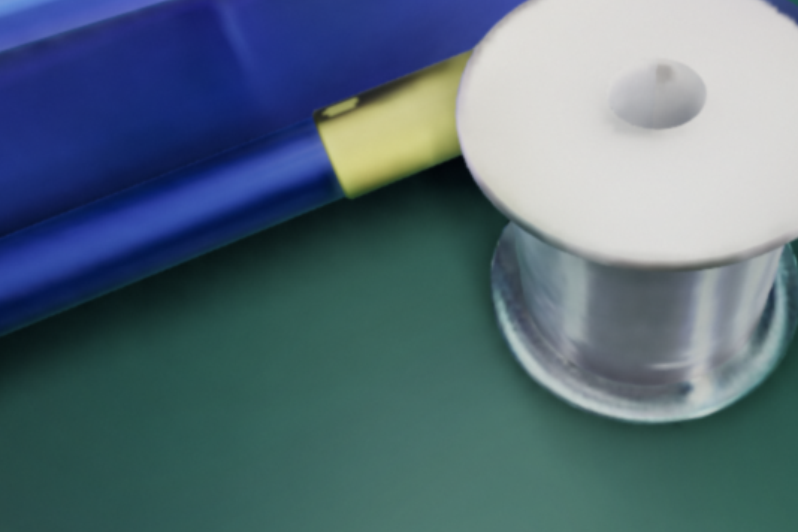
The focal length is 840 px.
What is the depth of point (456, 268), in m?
0.205
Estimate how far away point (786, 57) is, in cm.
15.1
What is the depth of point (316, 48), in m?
0.204
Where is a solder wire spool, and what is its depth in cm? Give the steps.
Location: (588, 97)
Opposite edges: (455, 114), (790, 244)
Size in the image = sqrt((790 - 455)^2 + (244 - 114)^2) = 359 px
Physical size ≈ 6.0 cm
Depth = focal length * physical size / size in the image = 840 * 6.0 / 359 = 14.0 cm
